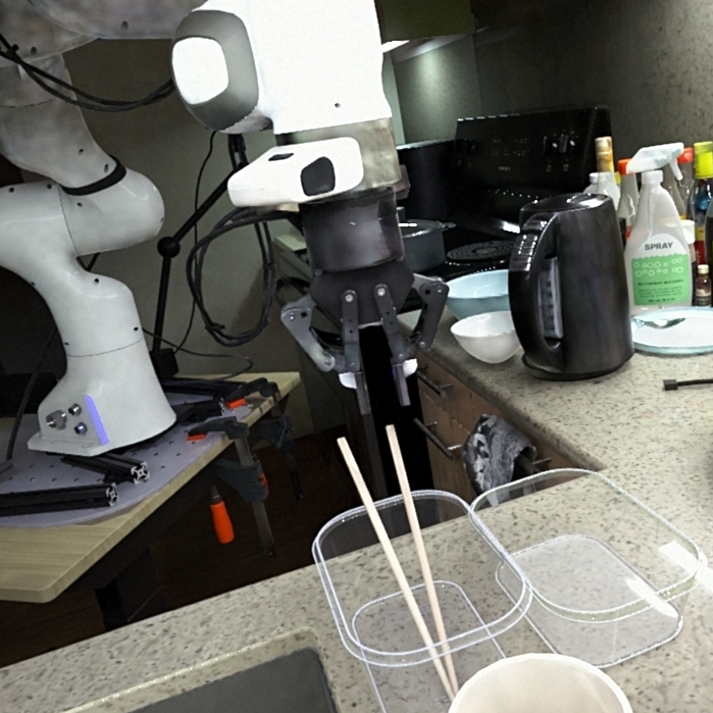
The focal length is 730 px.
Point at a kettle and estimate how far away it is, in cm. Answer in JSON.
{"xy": [571, 296], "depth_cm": 96.5}
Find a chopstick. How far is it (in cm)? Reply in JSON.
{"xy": [393, 442], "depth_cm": 64.7}
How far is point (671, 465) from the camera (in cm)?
76.0
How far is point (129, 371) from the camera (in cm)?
108.7
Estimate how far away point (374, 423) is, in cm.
154.6
